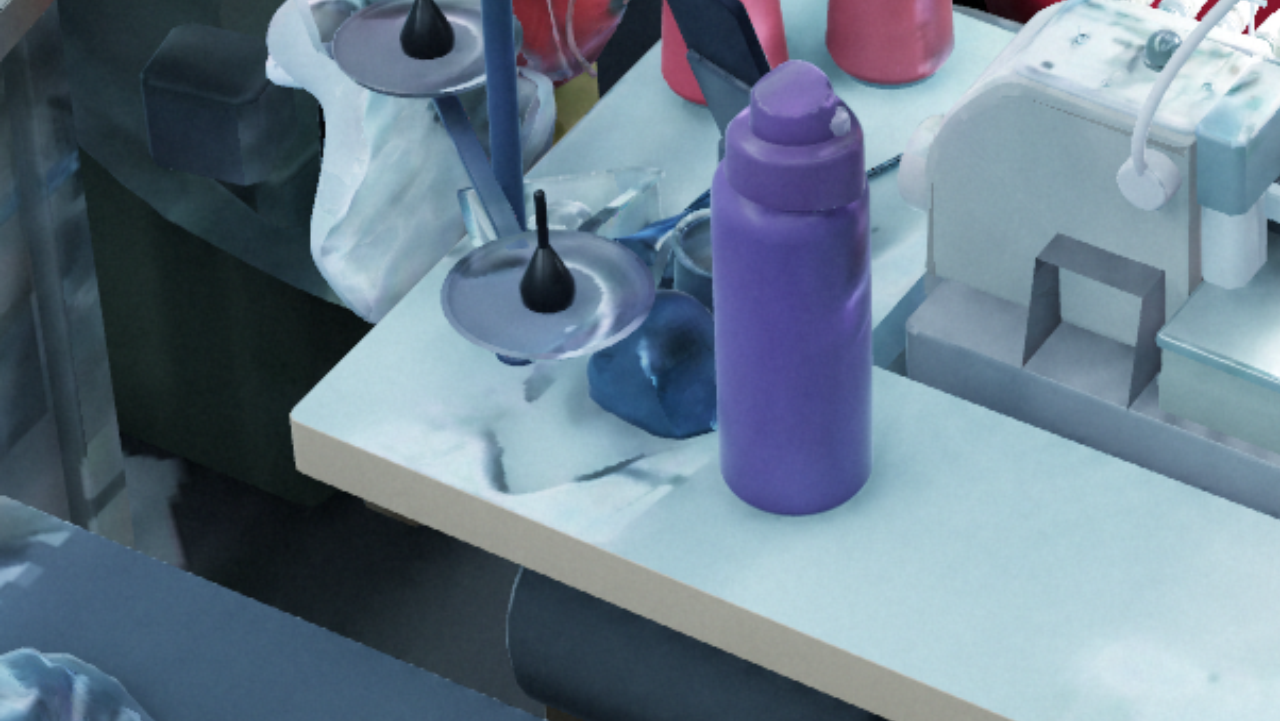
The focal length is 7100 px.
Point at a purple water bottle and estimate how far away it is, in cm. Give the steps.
Pixel: (806, 432)
Edges: (714, 337), (871, 335)
Size in the image = sqrt((871 - 714)^2 + (337 - 335)^2) = 157 px
Real size ≈ 9.1 cm
Distance = focal length * real size / size in the image = 7100 * 9.1 / 157 = 411.5 cm
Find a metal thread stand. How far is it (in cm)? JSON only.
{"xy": [530, 320], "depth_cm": 412.4}
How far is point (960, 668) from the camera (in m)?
4.101
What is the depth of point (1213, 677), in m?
4.093
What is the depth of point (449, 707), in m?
4.269
